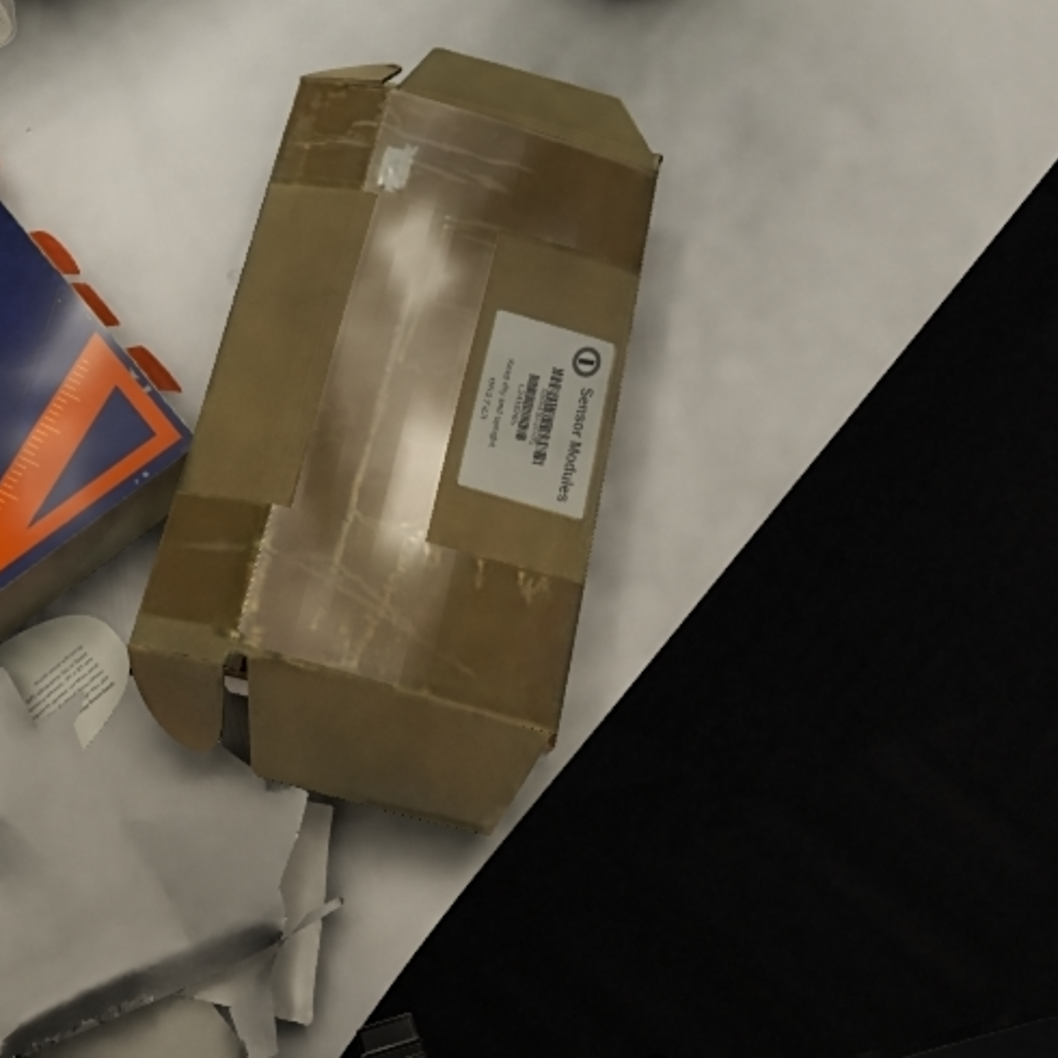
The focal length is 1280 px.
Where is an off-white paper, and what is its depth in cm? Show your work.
Position in the image: (87, 642)
Edge pixels: (6, 641), (120, 699)
Apparent size = sqrt((120 - 6)^2 + (699 - 641)^2) = 128 px
Real size ≈ 5.3 cm
Distance = focal length * real size / apparent size = 1280 * 5.3 / 128 = 53.0 cm
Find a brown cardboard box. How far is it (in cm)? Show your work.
Position in the image: (460, 387)
Edge pixels: (314, 792), (513, 69)
Apparent size = sqrt((513 - 314)^2 + (792 - 69)^2) = 750 px
Real size ≈ 31.0 cm
Distance = focal length * real size / apparent size = 1280 * 31.0 / 750 = 52.9 cm
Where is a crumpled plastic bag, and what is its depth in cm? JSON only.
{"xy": [152, 888], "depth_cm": 46.7}
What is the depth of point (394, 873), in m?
0.488
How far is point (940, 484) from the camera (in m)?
1.320
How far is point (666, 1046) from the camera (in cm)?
112.8
